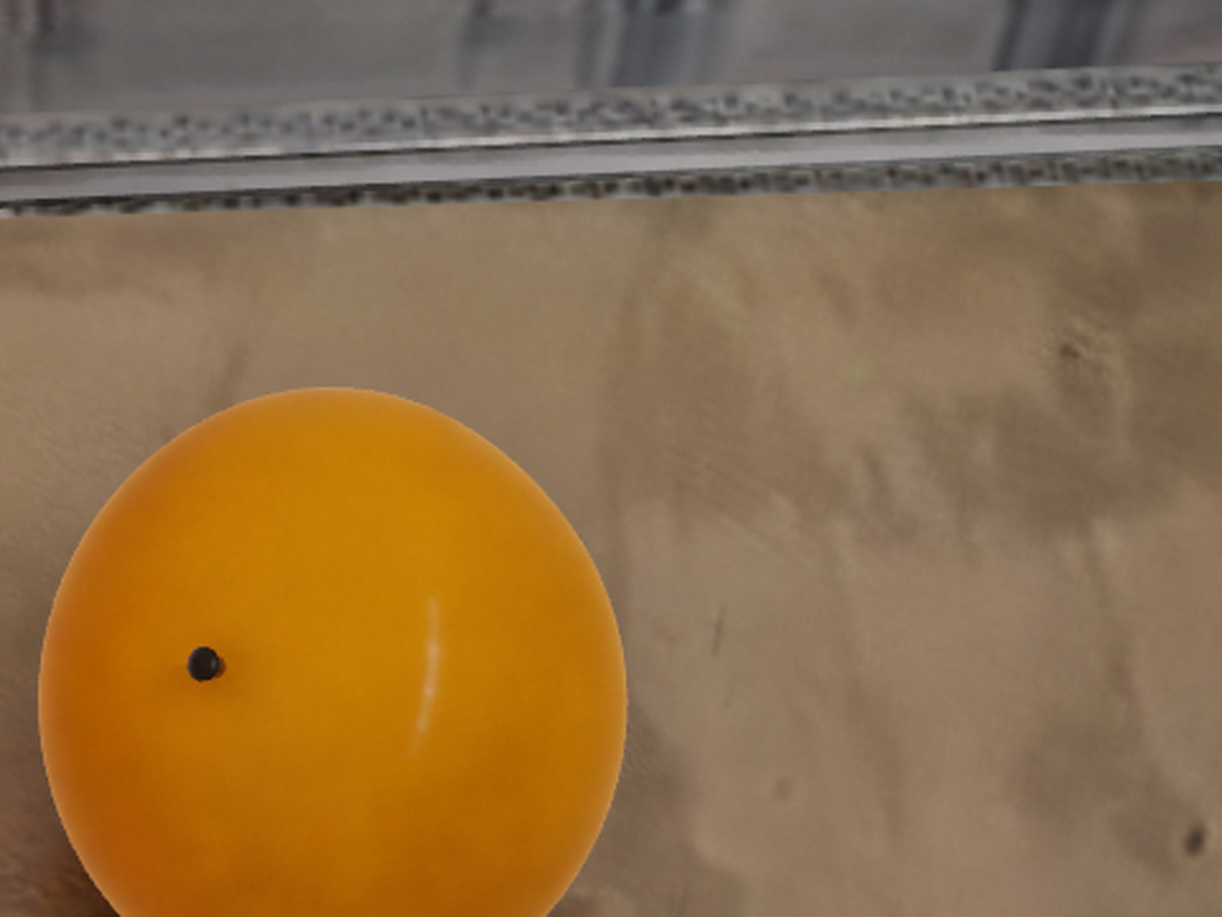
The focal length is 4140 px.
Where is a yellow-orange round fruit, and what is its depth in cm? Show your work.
Location: (360, 668)
Edge pixels: (40, 652), (623, 652)
Apparent size = 623 - 40 = 583 px
True size ≈ 7.3 cm
Distance = focal length · true size / apparent size = 4140 · 7.3 / 583 = 51.8 cm
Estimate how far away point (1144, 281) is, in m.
0.637
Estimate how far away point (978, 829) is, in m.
0.578
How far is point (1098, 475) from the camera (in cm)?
61.5
